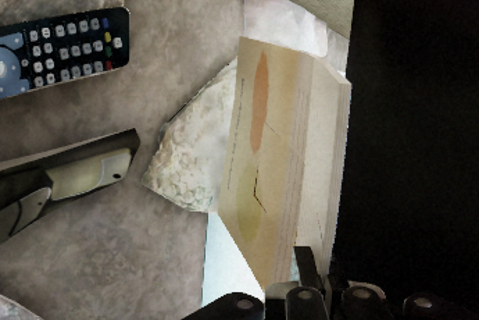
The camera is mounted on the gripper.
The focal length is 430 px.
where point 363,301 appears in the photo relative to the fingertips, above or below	below
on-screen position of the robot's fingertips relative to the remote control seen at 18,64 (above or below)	below
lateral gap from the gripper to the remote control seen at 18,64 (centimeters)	left by 15.9
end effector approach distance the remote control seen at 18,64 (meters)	0.084
